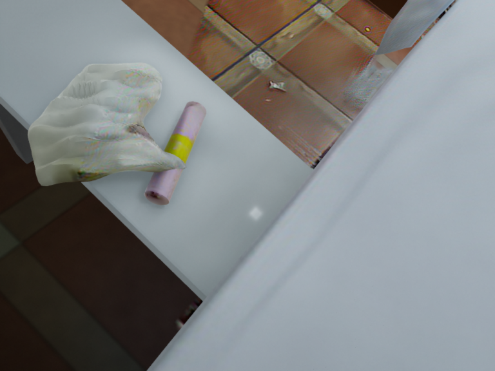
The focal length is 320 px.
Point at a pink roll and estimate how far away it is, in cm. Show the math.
Position in the image: (191, 124)
Edge pixels: (176, 125), (197, 135)
Size in pixels = sqrt((197 - 176)^2 + (135 - 125)^2) = 23 px
Real size ≈ 3.0 cm
Depth = focal length * real size / size in pixels = 320 * 3.0 / 23 = 41.7 cm
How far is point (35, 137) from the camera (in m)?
0.35
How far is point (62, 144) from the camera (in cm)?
33.4
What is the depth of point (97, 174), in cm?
34.7
